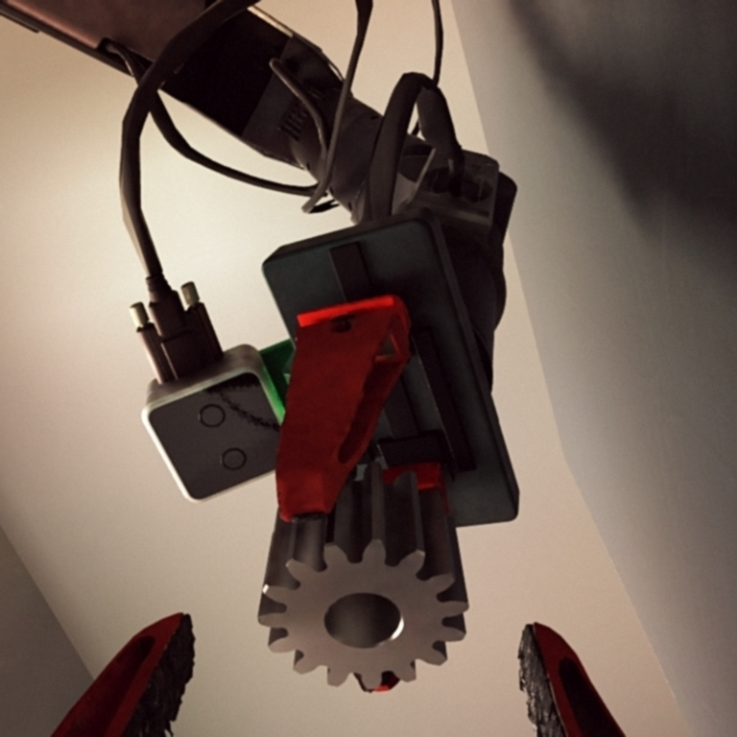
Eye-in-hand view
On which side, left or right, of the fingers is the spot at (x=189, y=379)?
Left
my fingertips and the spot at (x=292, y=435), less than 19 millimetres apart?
No
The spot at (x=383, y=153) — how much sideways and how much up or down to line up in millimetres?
7 millimetres to the right; 94 millimetres up
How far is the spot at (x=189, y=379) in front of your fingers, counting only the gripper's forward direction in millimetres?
96 millimetres
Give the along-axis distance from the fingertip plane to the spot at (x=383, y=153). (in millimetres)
115 millimetres
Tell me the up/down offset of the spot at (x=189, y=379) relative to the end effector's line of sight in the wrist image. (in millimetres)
22 millimetres up
